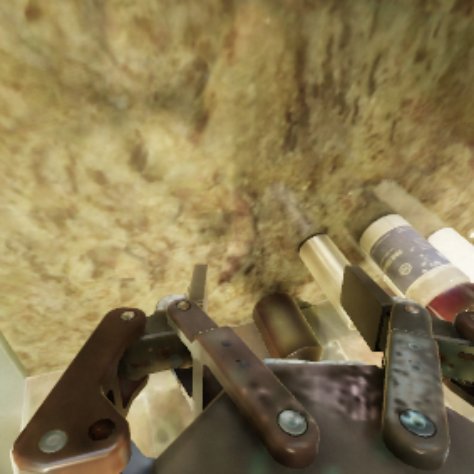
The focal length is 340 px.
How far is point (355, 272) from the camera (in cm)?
15.1
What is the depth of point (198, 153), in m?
0.209
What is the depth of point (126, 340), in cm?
10.3
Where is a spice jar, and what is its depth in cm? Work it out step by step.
Location: (387, 250)
Endpoints: (368, 226), (442, 291)
Size in pixels = sqrt((442 - 368)^2 + (291 - 226)^2) = 98 px
Real size ≈ 8.0 cm
Distance = focal length * real size / size in pixels = 340 * 8.0 / 98 = 27.8 cm
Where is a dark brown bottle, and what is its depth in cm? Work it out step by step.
Location: (277, 322)
Endpoints: (264, 345), (306, 320)
Size in pixels = sqrt((306 - 264)^2 + (345 - 320)^2) = 49 px
Real size ≈ 4.6 cm
Distance = focal length * real size / size in pixels = 340 * 4.6 / 49 = 31.9 cm
